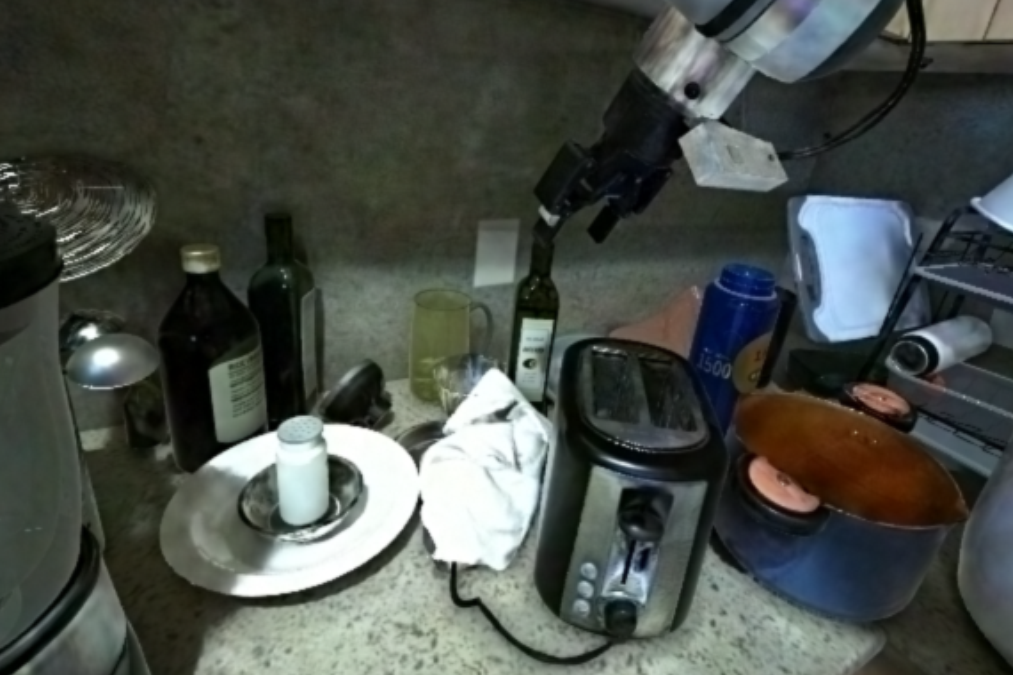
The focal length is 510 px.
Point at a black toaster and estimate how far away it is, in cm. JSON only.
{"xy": [633, 553], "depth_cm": 41.0}
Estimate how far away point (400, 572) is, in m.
0.49
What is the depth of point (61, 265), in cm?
23.2
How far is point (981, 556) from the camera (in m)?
0.50
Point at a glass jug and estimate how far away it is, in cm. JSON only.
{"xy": [436, 322], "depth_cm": 70.6}
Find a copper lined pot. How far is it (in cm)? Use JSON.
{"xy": [845, 519], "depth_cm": 45.7}
